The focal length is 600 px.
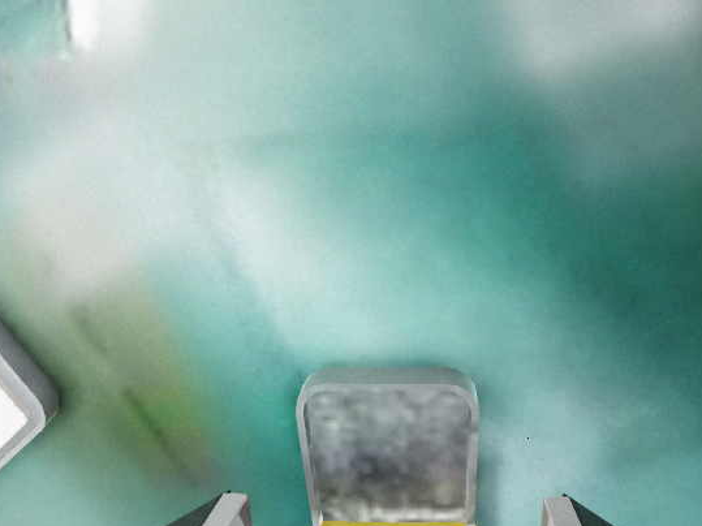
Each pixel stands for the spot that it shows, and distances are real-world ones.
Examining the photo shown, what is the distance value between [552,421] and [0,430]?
0.574ft

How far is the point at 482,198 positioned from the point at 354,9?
0.054 meters

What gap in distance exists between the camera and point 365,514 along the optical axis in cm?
16.5

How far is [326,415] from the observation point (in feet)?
0.508

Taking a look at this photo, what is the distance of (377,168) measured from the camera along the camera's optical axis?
14.2cm

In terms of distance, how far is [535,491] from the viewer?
16.7cm

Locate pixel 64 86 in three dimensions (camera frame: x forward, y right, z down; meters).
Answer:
(0.145, -0.077, -0.048)

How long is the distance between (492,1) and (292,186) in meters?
0.065

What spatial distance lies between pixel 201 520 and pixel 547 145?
11.9 cm

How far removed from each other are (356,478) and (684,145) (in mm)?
125

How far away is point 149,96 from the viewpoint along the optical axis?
0.143 m

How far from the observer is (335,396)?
15.3 centimetres

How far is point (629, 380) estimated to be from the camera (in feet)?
0.497

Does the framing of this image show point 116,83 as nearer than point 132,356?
Yes

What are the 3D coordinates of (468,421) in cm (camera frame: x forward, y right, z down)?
(15.0, 3.0, 4.1)

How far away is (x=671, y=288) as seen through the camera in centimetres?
14.2

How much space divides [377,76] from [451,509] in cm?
12.0

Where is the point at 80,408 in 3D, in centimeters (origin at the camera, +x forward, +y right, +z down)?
(17.7, -8.9, 4.5)

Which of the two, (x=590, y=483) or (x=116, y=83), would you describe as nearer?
(x=116, y=83)

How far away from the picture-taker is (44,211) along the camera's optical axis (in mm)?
157
